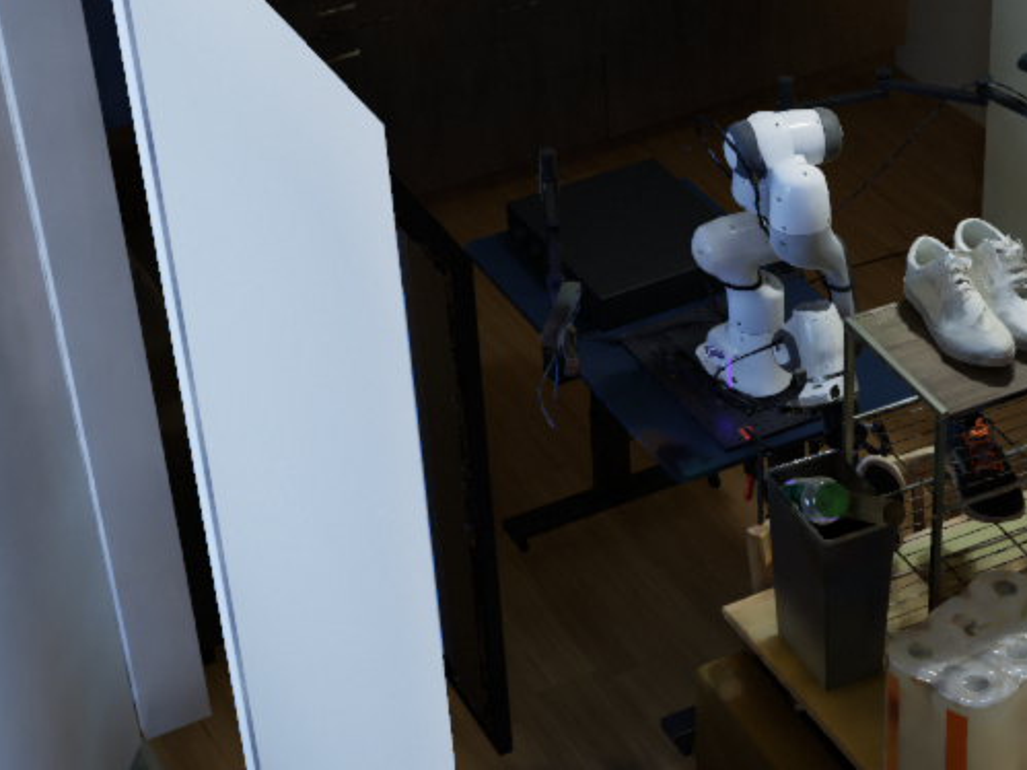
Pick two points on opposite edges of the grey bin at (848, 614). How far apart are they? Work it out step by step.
Real size ≈ 40.9 cm
Edge pixels: (826, 451), (845, 685)
Size in the image = sqrt((845 - 826)^2 + (685 - 451)^2) = 235 px
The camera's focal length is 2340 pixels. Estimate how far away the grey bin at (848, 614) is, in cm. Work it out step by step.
Depth = focal length * real size / size in the image = 2340 * 40.9 / 235 = 407.3 cm
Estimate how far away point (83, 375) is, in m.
4.667
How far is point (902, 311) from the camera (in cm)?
394.0
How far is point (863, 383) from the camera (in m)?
4.748
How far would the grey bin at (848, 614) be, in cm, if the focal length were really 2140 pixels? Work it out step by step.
Depth = focal length * real size / size in the image = 2140 * 40.9 / 235 = 372.5 cm
